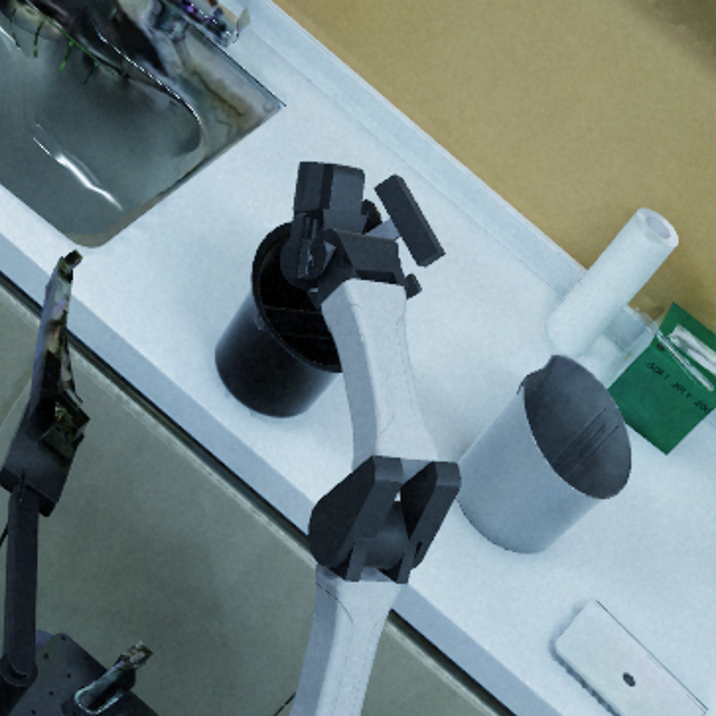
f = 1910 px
So how long's the grey bin @ 513,476? Roughly is fine.
Answer: 0.2 m.
Does the white paper roll have a width larger than 0.12 m?
[A] Yes
[B] No
Answer: B
Guess the length of the white paper roll.
[A] 0.2 m
[B] 0.1 m
Answer: A
Determine whether the grey bin @ 513,476 is narrower than 0.2 m.
[A] Yes
[B] No
Answer: A
how far the green tissue box @ 657,393 from the grey bin @ 513,476
[A] 2.2 m
[B] 0.4 m
[C] 0.6 m
[D] 1.2 m
Answer: B
